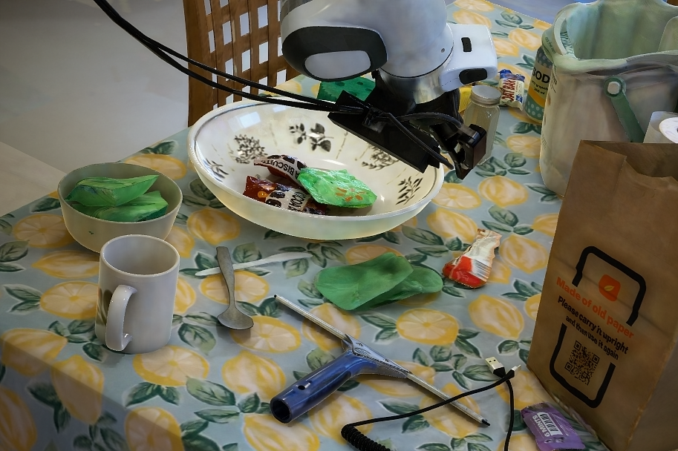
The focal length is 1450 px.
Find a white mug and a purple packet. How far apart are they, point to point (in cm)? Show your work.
White mug: at (131, 291), depth ≈ 148.4 cm
Purple packet: at (562, 435), depth ≈ 151.7 cm
Offset in the image plane ≈ 47.3 cm
Depth offset = 151.7 - 148.4 = 3.3 cm
Distance = sqrt(offset in the image plane^2 + depth offset^2) = sqrt(47.3^2 + 3.3^2) = 47.4 cm
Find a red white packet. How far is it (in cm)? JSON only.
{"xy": [465, 265], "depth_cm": 177.2}
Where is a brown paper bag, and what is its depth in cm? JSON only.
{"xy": [640, 347], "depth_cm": 147.7}
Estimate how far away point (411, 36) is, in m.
1.505
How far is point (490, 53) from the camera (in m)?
1.586
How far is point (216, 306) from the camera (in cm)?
163.9
